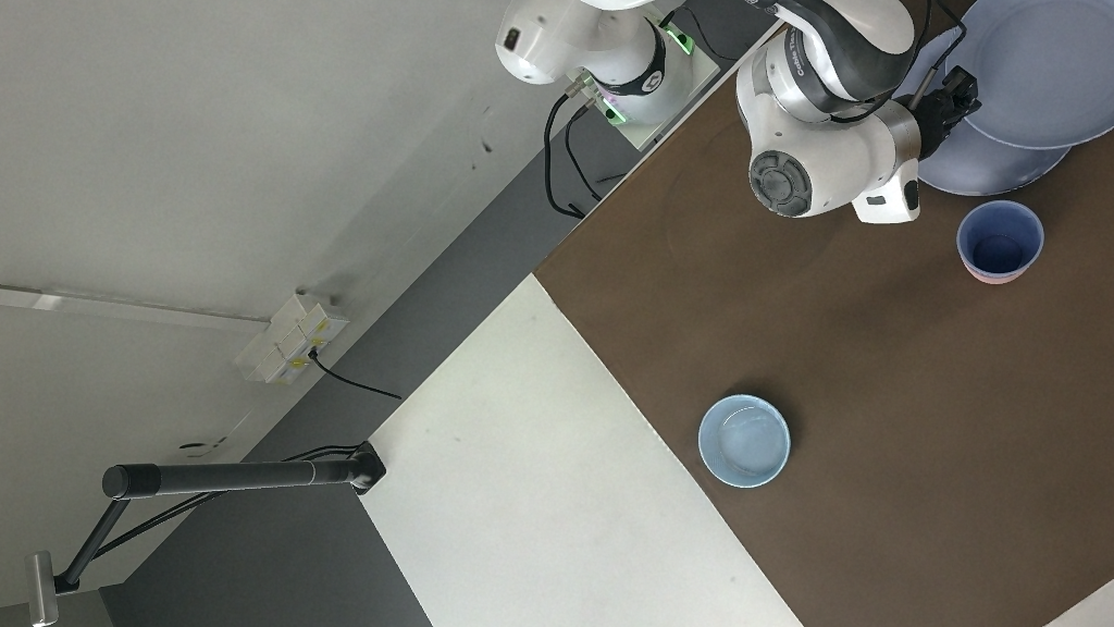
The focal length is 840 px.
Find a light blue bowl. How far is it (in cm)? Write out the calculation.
Position in the image: (749, 437)
Opposite edges: (710, 407), (777, 474)
Size in pixels = sqrt((777 - 710)**2 + (474 - 407)**2) = 95 px
Real size ~ 12.1 cm
Depth = focal length * real size / size in pixels = 840 * 12.1 / 95 = 107.0 cm
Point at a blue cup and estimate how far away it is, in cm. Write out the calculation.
Position in the image: (1005, 226)
Opposite edges: (971, 267), (1029, 209)
Size in pixels = sqrt((1029 - 971)**2 + (267 - 209)**2) = 82 px
Real size ~ 9.4 cm
Depth = focal length * real size / size in pixels = 840 * 9.4 / 82 = 96.3 cm
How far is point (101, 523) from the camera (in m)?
1.029
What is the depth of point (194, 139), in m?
1.527
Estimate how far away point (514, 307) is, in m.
1.335
